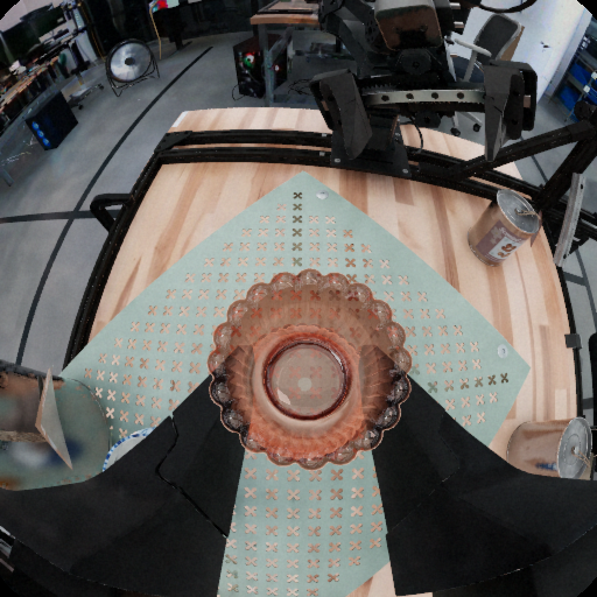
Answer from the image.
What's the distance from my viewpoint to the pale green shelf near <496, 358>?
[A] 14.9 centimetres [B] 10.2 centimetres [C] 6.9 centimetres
[A] 14.9 centimetres
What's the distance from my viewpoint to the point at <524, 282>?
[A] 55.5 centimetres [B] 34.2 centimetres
[B] 34.2 centimetres
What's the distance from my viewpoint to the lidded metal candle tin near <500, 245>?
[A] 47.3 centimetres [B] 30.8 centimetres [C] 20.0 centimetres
[B] 30.8 centimetres
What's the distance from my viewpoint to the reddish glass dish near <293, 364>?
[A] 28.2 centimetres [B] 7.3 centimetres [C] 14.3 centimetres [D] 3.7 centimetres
[B] 7.3 centimetres
